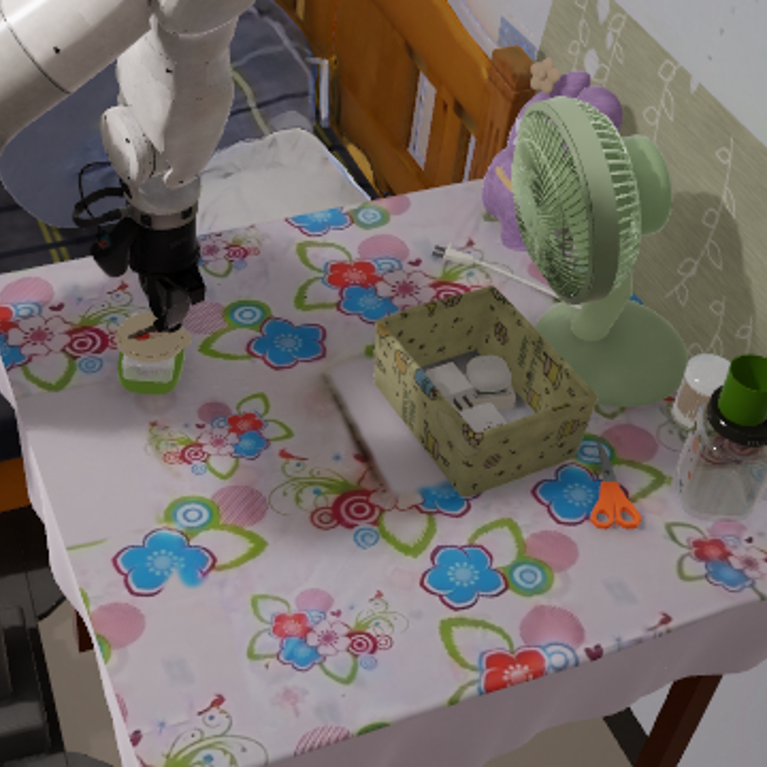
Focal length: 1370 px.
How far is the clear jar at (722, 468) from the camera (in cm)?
138.5
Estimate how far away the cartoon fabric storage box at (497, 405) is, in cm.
153.7
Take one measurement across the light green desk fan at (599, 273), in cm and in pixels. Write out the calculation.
True size ≈ 34.9 cm
Opposite edges: (583, 102), (612, 406)
Size in the image = √((612 - 583)² + (406 - 102)²) = 305 px
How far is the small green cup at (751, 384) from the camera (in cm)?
138.9
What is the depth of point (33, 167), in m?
2.21
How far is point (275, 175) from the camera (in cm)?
215.7
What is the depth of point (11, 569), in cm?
221.1
